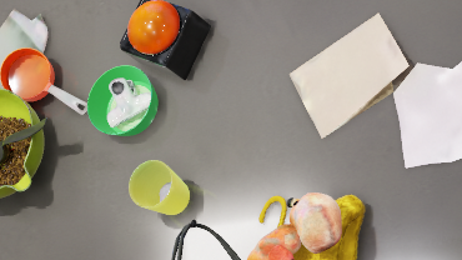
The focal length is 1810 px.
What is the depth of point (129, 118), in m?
2.97
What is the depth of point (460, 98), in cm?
273.7
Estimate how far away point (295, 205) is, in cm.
268.5
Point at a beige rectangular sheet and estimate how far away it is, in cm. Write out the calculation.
Location: (350, 71)
Endpoints: (305, 106), (397, 45)
Size in pixels = sqrt((397 - 305)**2 + (106 - 45)**2) = 110 px
True size ~ 17.5 cm
Depth = focal length * true size / size in pixels = 1810 * 17.5 / 110 = 288.0 cm
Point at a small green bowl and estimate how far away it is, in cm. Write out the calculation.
Location: (104, 99)
Endpoints: (87, 100), (158, 100)
Size in pixels = 158 - 87 = 71 px
True size ~ 12.3 cm
Depth = focal length * true size / size in pixels = 1810 * 12.3 / 71 = 313.6 cm
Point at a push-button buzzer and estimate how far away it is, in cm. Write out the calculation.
Location: (170, 50)
Endpoints: (129, 20), (199, 52)
Size in pixels = sqrt((199 - 129)**2 + (52 - 20)**2) = 77 px
True size ~ 13.2 cm
Depth = focal length * true size / size in pixels = 1810 * 13.2 / 77 = 310.3 cm
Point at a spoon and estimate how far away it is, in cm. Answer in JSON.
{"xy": [0, 155], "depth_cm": 305.6}
